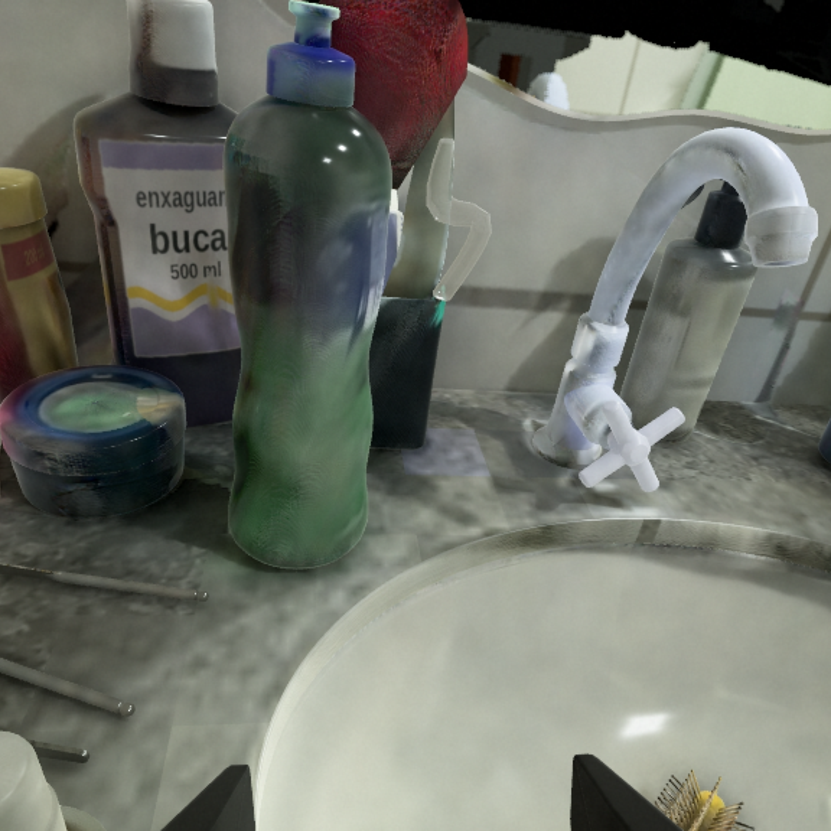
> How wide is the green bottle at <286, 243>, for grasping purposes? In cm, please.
Around 5 centimeters, I'd say.
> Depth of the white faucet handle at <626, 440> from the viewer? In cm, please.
Somewhere near 32 centimeters.
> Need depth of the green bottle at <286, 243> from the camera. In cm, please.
21 centimeters from the camera.
